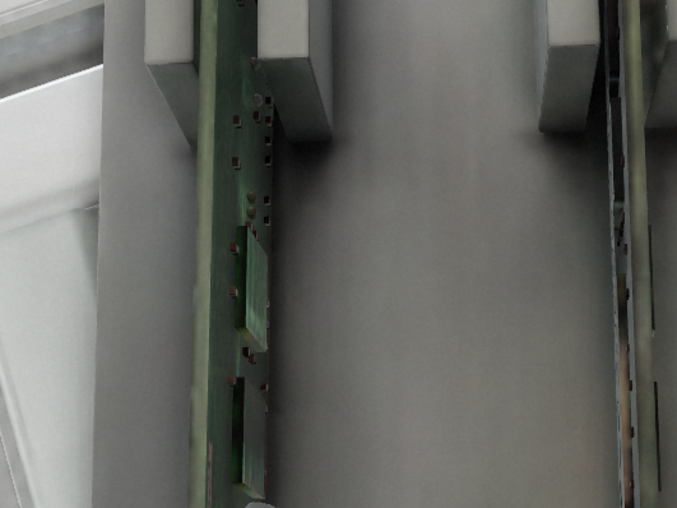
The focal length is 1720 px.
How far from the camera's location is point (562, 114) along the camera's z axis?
17.0 centimetres

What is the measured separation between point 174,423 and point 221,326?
0.027 m

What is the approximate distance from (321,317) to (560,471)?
0.092ft

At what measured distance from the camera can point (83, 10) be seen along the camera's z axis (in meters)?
0.202

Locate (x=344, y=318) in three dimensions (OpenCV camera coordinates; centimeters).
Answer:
(0.1, 0.6, 17.3)

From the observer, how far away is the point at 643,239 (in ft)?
0.463

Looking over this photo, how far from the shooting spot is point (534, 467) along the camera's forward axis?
167 millimetres

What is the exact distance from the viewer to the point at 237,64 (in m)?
0.159

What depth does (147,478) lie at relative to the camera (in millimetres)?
170

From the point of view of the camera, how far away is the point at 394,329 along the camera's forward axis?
0.172 meters

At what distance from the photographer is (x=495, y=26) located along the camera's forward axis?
0.587 feet

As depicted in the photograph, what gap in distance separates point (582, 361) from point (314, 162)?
34 mm

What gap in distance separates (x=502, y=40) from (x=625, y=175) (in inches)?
1.27

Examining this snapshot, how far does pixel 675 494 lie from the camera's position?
165 millimetres

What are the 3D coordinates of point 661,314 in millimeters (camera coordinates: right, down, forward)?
(32, 6, 170)

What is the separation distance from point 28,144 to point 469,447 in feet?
0.193

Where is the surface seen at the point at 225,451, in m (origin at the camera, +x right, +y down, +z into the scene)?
(-0.010, 0.017, 0.148)

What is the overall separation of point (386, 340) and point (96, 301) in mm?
32
